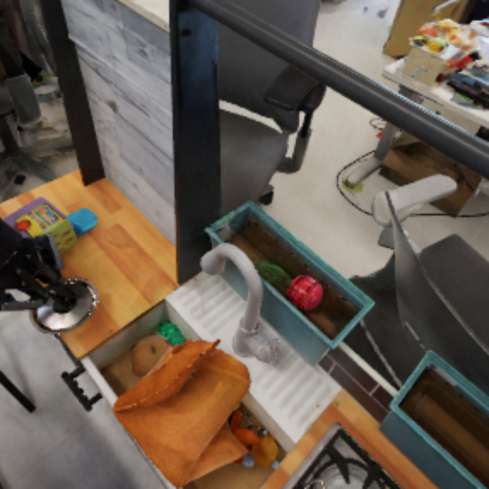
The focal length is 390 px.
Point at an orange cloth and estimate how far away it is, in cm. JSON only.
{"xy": [164, 418], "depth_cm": 56.2}
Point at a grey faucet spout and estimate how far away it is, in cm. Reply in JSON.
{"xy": [217, 260], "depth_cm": 57.7}
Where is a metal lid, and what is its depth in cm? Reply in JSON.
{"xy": [72, 315], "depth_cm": 61.4}
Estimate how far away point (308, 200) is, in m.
1.75
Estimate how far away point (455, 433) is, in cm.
48.8
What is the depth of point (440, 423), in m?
0.49
